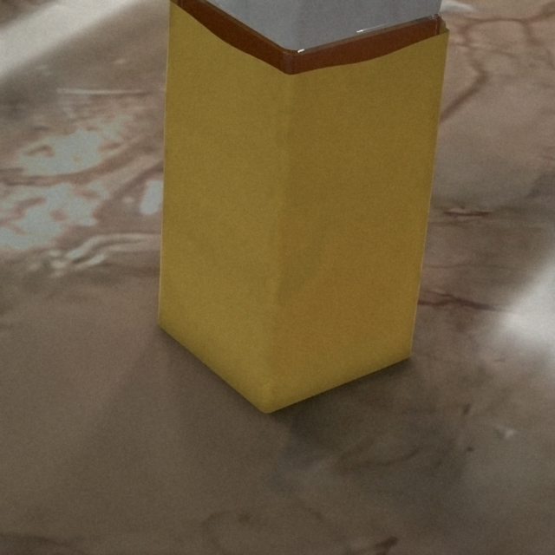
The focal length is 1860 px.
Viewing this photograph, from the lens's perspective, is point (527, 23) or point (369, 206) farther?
point (527, 23)

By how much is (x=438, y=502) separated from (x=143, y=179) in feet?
0.612

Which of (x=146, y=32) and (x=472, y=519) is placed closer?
(x=472, y=519)

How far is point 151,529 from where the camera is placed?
47.3 cm

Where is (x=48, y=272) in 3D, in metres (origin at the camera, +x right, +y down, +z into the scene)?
(-0.071, -0.001, 0.573)

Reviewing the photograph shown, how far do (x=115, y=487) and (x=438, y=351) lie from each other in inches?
4.50

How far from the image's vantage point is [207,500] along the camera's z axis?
0.484 metres

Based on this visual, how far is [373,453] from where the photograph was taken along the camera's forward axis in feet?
1.657

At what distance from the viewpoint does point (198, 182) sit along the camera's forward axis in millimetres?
511

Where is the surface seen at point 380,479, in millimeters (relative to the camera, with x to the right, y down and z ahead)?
(27, 54, 496)

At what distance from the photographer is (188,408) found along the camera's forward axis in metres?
0.517

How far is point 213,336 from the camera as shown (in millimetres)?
528

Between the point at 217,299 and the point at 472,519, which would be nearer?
the point at 472,519

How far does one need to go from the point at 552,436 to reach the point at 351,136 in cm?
10.4

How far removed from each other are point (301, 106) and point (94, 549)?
0.402 feet

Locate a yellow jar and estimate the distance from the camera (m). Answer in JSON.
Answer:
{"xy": [334, 167], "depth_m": 0.487}

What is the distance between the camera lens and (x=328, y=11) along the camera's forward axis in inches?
18.16

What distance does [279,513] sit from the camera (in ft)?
1.578
